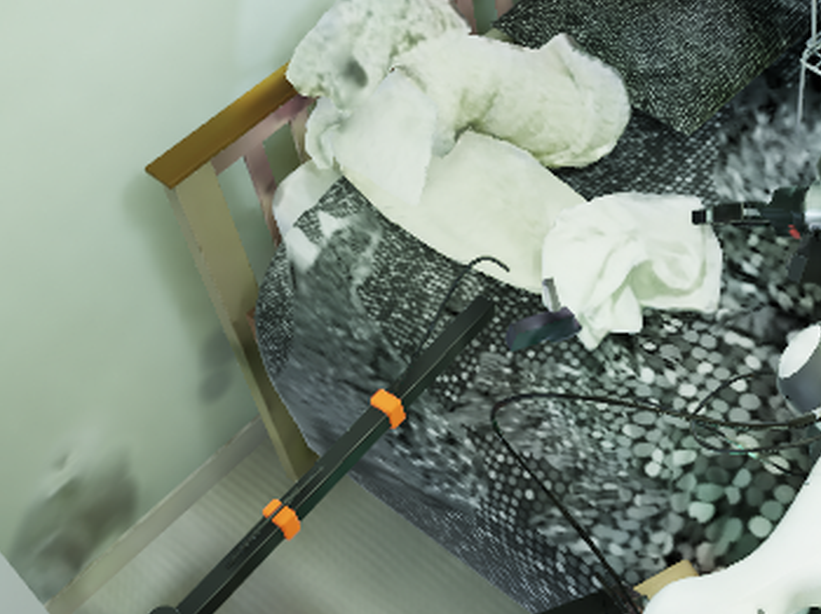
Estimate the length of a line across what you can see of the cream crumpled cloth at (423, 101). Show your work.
Actual size ≈ 45.6 cm
Edge pixels: (302, 39), (551, 167)
Apparent size = √((551 - 302)² + (167 - 39)²) = 280 px
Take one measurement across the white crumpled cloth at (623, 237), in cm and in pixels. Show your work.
Actual size ≈ 17.6 cm
Edge pixels: (611, 194), (645, 308)
Apparent size = √((645 - 611)² + (308 - 194)²) = 119 px
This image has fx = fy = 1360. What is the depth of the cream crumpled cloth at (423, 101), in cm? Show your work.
Depth = focal length × actual size / apparent size = 1360 × 45.6 / 280 = 221.5 cm
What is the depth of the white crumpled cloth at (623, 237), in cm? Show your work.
Depth = focal length × actual size / apparent size = 1360 × 17.6 / 119 = 201.1 cm
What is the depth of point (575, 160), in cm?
216.8
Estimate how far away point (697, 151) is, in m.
2.263
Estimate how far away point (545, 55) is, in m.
2.199
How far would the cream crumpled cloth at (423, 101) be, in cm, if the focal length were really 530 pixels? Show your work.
Depth = focal length × actual size / apparent size = 530 × 45.6 / 280 = 86.3 cm
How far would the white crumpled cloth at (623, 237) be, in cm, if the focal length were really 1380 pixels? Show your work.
Depth = focal length × actual size / apparent size = 1380 × 17.6 / 119 = 204.1 cm
